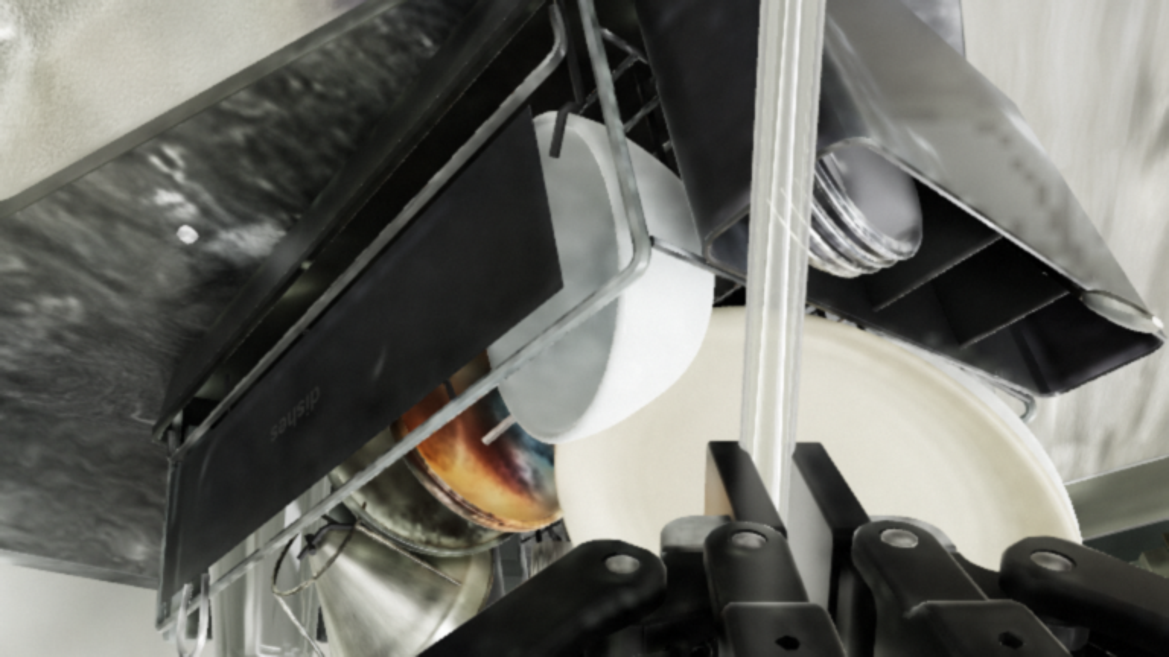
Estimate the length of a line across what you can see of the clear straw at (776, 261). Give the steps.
True span ≈ 1.0 cm
Edge pixels: (747, 260), (808, 264)
Apparent span = sqrt((808 - 747)^2 + (264 - 260)^2) = 61 px
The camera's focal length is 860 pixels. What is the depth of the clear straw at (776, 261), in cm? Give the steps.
Distance from the camera = focal length * true span / apparent span = 860 * 1.0 / 61 = 14.1 cm
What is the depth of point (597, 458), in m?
0.409
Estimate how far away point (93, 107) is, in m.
0.423
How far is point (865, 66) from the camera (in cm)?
26.3
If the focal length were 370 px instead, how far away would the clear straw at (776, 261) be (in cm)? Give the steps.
Distance from the camera = focal length * true span / apparent span = 370 * 1.0 / 61 = 6.1 cm
